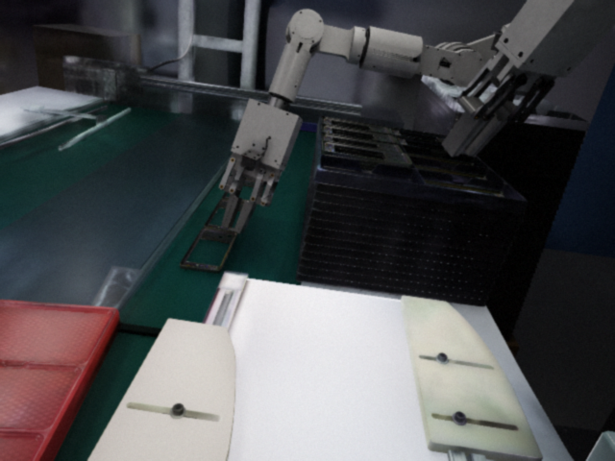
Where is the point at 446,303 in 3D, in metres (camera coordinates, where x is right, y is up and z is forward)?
(0.186, -0.099, 0.609)

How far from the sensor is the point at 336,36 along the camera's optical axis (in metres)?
0.79

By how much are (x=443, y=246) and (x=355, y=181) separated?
19.8 centimetres

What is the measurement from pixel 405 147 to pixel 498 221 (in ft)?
1.01

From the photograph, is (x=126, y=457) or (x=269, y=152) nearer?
(x=126, y=457)

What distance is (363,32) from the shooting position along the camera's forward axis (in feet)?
2.54

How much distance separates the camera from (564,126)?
1.20 metres

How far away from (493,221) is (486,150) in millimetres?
525

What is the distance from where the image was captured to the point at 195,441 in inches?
14.81

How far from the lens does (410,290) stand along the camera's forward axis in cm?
84.1

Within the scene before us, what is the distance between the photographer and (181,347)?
0.47m

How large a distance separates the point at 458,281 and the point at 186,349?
54.0 cm

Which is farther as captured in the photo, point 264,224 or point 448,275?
point 264,224

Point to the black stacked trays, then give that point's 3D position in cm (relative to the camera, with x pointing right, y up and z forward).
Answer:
(387,184), at (13.3, 7.6, 75.2)

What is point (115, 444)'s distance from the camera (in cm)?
36.4

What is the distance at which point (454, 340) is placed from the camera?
54.0 centimetres

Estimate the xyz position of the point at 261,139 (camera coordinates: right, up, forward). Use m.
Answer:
(-0.076, 0.151, 0.752)

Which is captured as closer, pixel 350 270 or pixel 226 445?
pixel 226 445

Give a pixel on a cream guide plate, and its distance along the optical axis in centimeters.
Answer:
(499, 418), 43.9 centimeters
